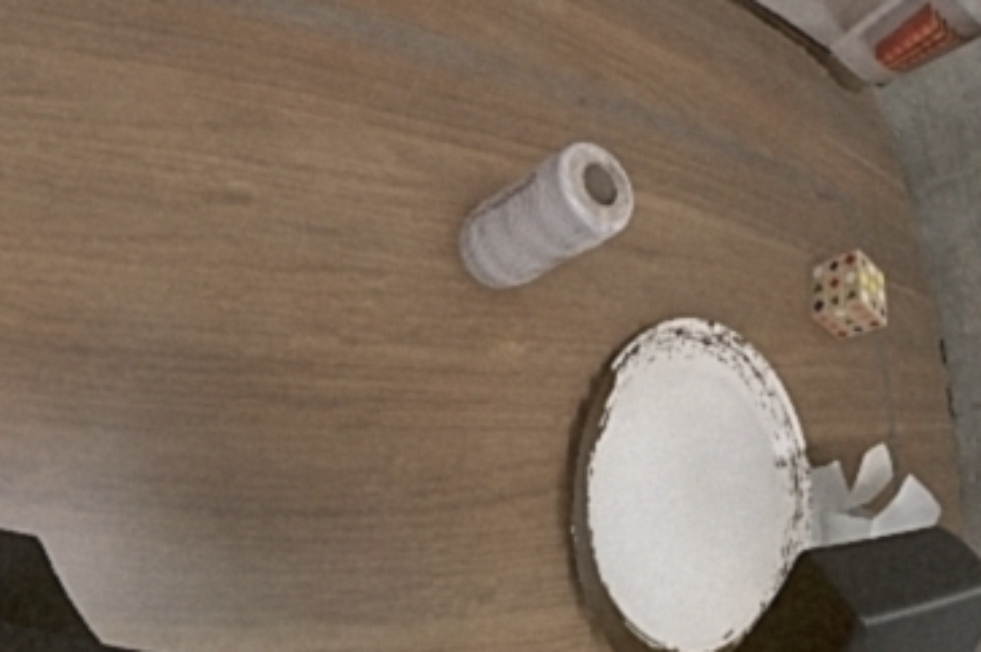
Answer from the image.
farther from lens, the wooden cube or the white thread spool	the wooden cube
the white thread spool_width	48 mm
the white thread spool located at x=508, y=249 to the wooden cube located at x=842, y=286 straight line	389 mm
